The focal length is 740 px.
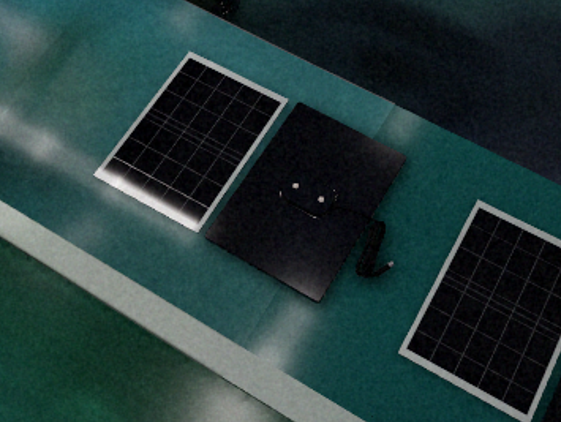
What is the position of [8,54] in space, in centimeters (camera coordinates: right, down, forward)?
(-35.4, -20.4, 96.1)

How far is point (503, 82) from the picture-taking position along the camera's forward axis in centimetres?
175.9

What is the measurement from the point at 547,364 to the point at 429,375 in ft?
0.413

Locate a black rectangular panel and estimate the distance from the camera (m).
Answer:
(327, 162), 0.874 m

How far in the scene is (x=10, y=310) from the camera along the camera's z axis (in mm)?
831

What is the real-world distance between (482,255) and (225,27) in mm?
444

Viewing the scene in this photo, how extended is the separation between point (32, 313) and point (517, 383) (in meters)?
0.531

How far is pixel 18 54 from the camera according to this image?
0.961 m

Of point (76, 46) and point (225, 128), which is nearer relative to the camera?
point (225, 128)

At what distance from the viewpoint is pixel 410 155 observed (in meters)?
0.882

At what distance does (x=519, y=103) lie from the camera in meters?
1.735

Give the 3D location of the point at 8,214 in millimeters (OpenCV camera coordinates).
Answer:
(-314, 3, 861)

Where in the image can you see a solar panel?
(201,136)

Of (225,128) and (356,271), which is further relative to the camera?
(225,128)

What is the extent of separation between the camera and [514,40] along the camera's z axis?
180.8cm

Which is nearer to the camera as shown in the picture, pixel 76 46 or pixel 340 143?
pixel 340 143

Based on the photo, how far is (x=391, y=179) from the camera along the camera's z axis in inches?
33.92

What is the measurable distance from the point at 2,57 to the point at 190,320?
1.448 ft

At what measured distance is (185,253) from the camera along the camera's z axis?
33.17 inches
